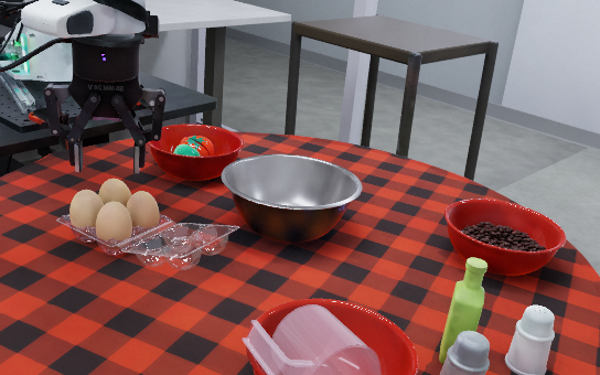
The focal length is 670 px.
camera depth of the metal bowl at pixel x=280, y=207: 85.4 cm.
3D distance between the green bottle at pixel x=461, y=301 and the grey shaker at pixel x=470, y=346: 6.1 cm.
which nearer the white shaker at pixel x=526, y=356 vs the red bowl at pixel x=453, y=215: The white shaker.
